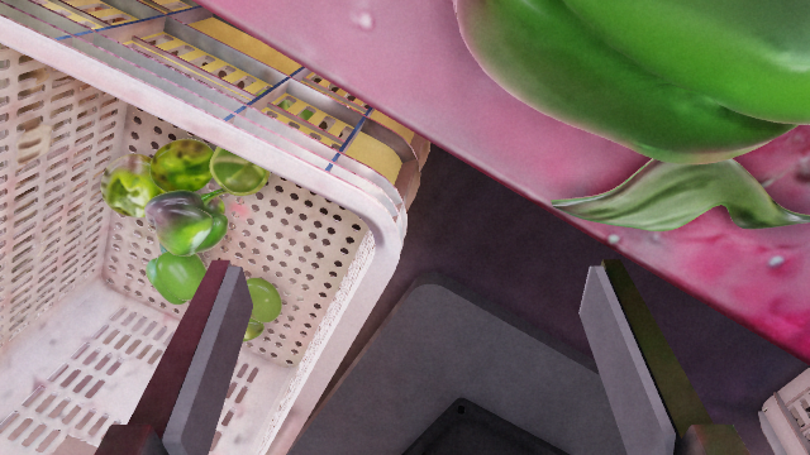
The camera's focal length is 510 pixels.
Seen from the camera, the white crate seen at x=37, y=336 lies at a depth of 65 centimetres.
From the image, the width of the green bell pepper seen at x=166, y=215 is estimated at 9 centimetres.
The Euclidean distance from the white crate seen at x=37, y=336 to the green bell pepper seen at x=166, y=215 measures 26 centimetres.
